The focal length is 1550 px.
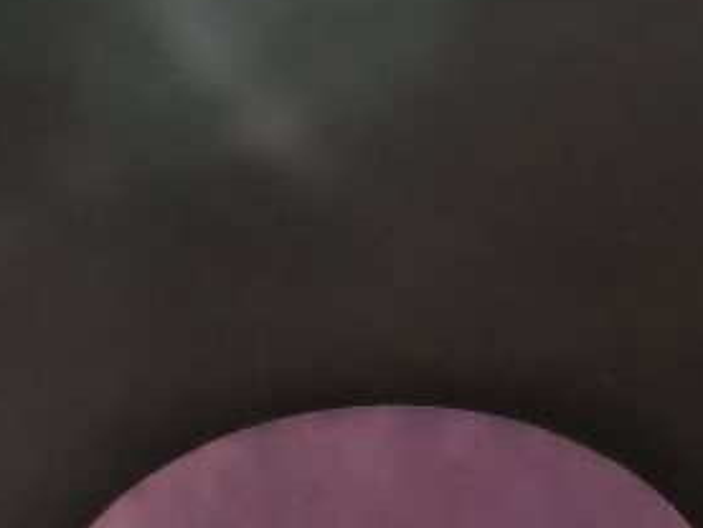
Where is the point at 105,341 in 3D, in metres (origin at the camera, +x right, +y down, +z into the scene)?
(-0.019, 0.006, 0.118)

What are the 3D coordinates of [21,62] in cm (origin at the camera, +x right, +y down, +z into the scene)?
(-2.2, -1.3, 10.4)

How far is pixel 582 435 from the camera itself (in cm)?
12.4

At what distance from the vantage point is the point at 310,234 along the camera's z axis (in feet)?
0.368

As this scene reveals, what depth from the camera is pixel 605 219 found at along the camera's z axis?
112mm

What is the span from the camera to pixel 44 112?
10.6cm

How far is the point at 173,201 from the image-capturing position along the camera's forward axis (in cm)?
11.0

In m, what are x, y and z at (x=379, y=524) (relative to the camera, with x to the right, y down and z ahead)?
(0.002, 0.016, 0.097)

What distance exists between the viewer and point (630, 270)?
0.114 metres

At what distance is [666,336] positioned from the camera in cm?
11.8

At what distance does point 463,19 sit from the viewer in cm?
10.2

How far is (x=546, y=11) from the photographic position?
10.2 centimetres
